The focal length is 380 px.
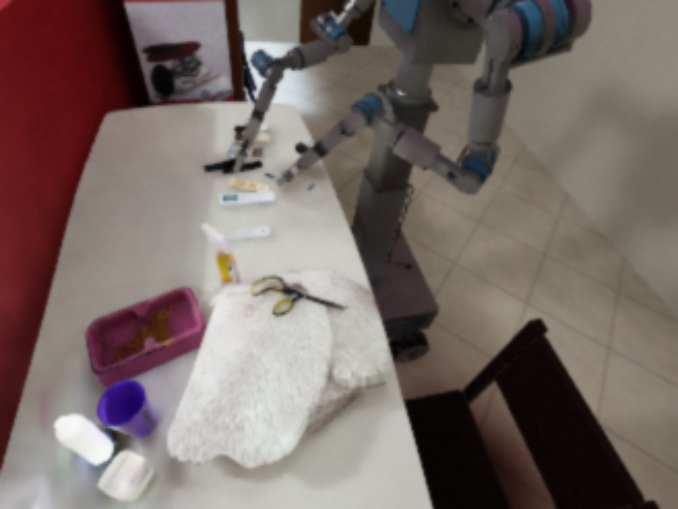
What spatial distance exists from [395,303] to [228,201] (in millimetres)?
855

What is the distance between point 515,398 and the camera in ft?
3.609

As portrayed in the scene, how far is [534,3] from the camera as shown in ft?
1.981

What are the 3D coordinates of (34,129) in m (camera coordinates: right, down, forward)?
(-0.900, -0.376, 1.107)

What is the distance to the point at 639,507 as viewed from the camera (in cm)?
76.5

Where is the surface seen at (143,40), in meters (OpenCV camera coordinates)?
(-0.839, -0.929, 1.576)

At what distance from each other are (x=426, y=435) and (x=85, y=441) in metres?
0.933

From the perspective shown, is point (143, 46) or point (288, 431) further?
point (143, 46)

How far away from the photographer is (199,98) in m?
1.868

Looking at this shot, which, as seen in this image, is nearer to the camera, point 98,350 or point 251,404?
point 251,404

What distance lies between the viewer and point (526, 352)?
1031 mm

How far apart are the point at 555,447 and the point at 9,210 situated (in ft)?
4.970

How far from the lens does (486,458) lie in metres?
1.238

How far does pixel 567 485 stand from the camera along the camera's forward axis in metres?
0.952

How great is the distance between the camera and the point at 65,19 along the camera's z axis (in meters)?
1.277

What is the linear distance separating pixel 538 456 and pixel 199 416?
0.857 metres

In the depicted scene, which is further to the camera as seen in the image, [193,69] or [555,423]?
[193,69]
